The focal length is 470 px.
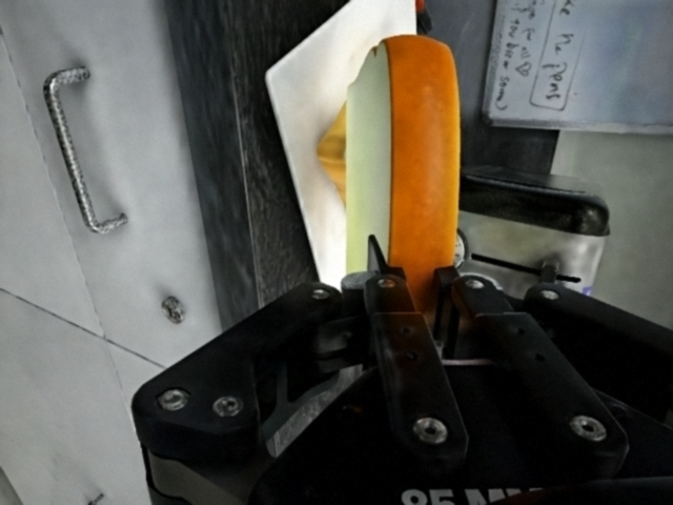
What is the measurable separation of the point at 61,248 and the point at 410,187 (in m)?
0.383

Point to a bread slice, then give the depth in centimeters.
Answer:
(385, 113), 14.6 centimeters

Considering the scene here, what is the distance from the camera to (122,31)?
0.263m

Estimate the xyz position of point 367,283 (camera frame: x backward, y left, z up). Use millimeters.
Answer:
(-128, -8, -8)

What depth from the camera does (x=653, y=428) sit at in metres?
0.084

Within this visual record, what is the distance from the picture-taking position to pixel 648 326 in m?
0.111

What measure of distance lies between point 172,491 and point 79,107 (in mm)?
300

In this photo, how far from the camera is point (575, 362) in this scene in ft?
0.418

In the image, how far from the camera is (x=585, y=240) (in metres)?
0.410

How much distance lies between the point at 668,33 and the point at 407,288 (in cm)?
65.0

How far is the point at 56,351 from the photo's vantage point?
532 millimetres

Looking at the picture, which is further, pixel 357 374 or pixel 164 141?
pixel 357 374

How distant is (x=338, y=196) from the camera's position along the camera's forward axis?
0.330m

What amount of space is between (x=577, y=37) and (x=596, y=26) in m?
0.023

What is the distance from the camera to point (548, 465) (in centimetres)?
7.6

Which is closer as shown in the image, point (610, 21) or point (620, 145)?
point (610, 21)

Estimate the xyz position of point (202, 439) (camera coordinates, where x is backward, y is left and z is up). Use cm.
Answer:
(-8.0, 2.3, -3.2)

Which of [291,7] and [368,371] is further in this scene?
[291,7]
